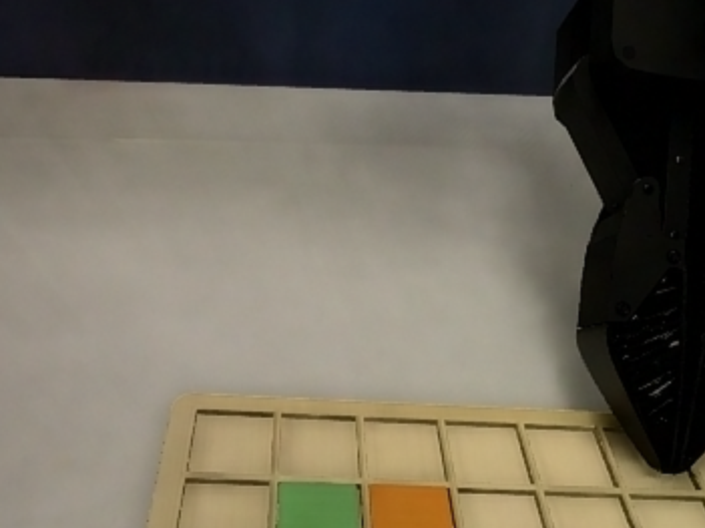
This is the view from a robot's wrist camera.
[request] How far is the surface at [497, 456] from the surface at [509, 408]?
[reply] It comes to 22 millimeters.
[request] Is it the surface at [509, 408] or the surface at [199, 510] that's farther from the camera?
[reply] The surface at [509, 408], I'd say.
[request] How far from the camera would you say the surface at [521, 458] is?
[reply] The depth is 237 millimeters.
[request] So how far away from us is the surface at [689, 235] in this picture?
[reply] That's 253 millimeters.
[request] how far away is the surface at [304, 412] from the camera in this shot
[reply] I'd say 241 millimeters.
